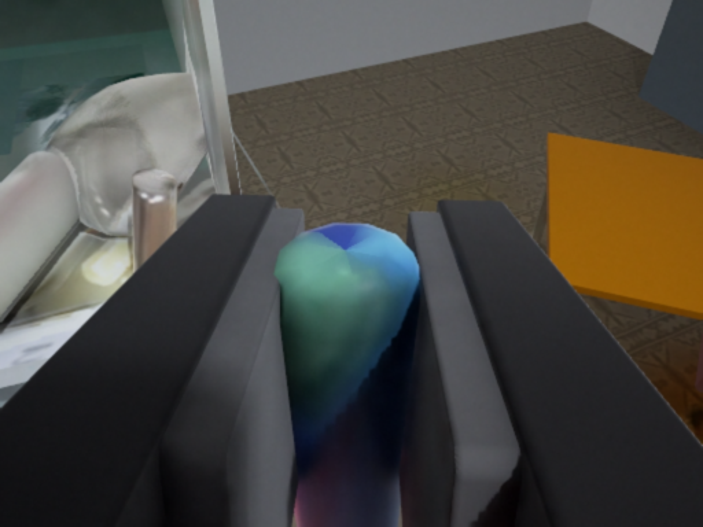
> Along the optical axis, what's the offset from the spot at <265, 356> to the spot at <396, 492>?
Options: 12 cm | 6 cm | 23 cm | 3 cm
3 cm
> So which is further, the spot at <368, 490> or the spot at <438, 453>?
Options: the spot at <438, 453> | the spot at <368, 490>
the spot at <368, 490>
> Find the depth of the spot at <177, 426>. Use centimeters. Roughly is fine.
3 cm.
> I'd like the distance from the camera to the spot at <304, 501>.
Options: 6 cm | 4 cm
6 cm
> How much distance lies between the spot at <368, 490> and the spot at <56, 453>, point to point (centimeters)? Roughly is fine.
4 cm.
> Measure the straight-line distance from the spot at <304, 501> to the spot at <438, 453>.
Options: 6 cm | 8 cm | 4 cm | 2 cm
4 cm
> I need to know: is the spot at <56, 453> over 4 cm from the camera?
Options: No | Yes
No
